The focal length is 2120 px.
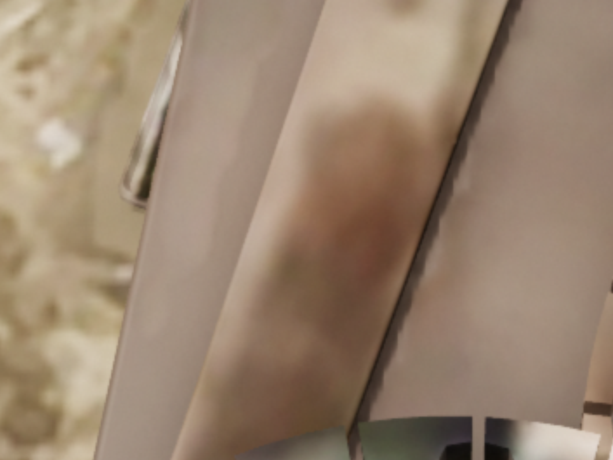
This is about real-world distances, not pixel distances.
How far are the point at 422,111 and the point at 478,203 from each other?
0.015 meters

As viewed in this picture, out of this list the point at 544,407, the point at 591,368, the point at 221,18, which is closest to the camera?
the point at 591,368

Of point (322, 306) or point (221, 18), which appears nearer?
point (322, 306)

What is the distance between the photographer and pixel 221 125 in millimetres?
294

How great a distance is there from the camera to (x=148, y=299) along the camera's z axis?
0.928 feet

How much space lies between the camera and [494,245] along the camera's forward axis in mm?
286

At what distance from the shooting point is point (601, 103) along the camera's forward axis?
295 millimetres

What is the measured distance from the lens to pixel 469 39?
0.971 ft

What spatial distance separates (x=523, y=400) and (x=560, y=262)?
2.0 centimetres

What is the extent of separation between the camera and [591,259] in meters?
0.285

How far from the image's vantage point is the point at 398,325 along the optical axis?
0.281 m

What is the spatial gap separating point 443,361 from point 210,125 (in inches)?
1.85

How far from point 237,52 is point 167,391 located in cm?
5.2

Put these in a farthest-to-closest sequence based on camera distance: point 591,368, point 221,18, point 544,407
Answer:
point 221,18 > point 544,407 > point 591,368

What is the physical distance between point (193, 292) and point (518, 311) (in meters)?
0.043

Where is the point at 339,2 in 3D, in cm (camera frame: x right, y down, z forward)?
(0.5, -3.2, 29.9)

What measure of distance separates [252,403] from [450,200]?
0.041 metres

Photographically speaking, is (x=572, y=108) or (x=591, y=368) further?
(x=572, y=108)

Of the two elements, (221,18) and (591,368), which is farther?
(221,18)

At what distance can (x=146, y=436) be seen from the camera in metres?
0.275

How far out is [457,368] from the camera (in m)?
0.278

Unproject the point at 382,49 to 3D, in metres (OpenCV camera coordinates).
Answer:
(0.011, -0.025, 0.295)

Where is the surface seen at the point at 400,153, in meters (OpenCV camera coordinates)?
(0.013, -0.010, 0.288)
